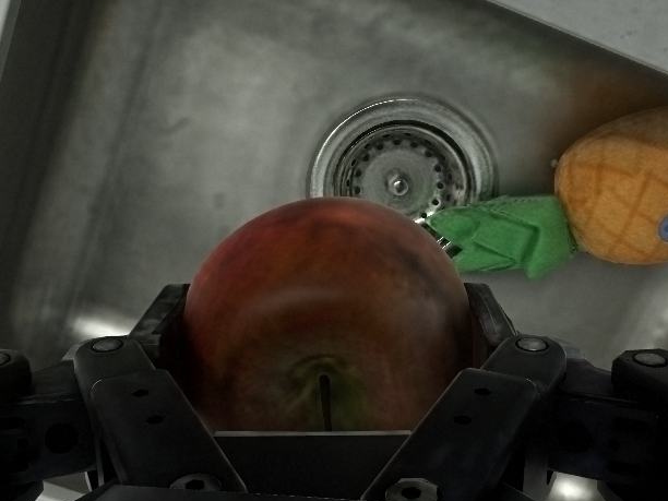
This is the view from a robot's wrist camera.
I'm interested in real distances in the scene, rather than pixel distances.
[INFO] the point at x=13, y=408–the point at x=93, y=171 distance: 350 mm.
[INFO] the plush pineapple located at x=666, y=207 range from camera: 391 mm.
[INFO] the point at x=258, y=46 camera distance: 445 mm.
[INFO] the point at x=13, y=408 z distance from camera: 132 mm.
[INFO] 3D dist the plush pineapple located at x=666, y=207 to the point at x=202, y=469: 352 mm.
[INFO] the point at x=202, y=469 camera range: 94 mm.
[INFO] Euclidean distance the point at x=365, y=243 to the point at x=258, y=46: 316 mm.
[INFO] the point at x=365, y=243 vs the point at x=93, y=171 nearer camera: The point at x=365, y=243.
